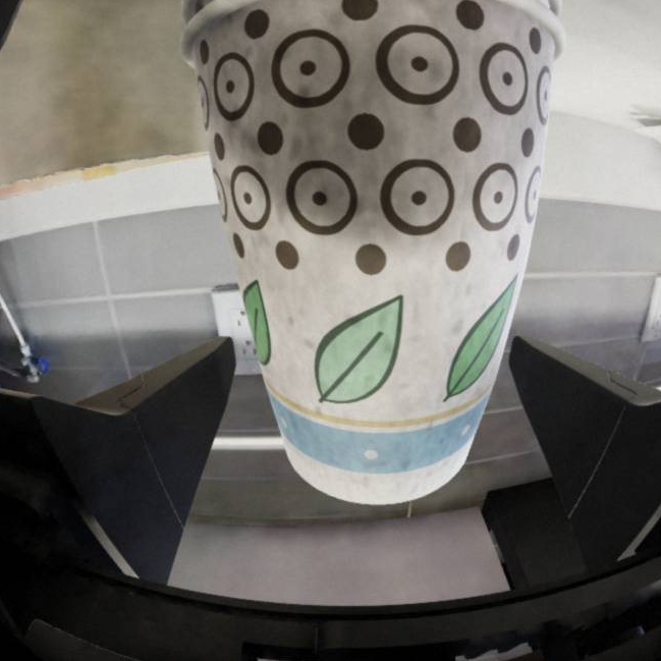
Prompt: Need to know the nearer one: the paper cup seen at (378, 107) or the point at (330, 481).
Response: The paper cup seen at (378, 107).

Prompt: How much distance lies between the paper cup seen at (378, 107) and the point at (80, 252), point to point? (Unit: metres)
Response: Approx. 0.478m.

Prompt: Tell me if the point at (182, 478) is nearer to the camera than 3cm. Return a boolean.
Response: False

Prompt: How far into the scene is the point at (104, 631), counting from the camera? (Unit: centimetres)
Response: Approx. 3.3cm.

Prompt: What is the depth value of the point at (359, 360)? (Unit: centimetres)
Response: Approx. 6.9cm.

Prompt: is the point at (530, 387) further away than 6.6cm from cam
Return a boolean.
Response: True

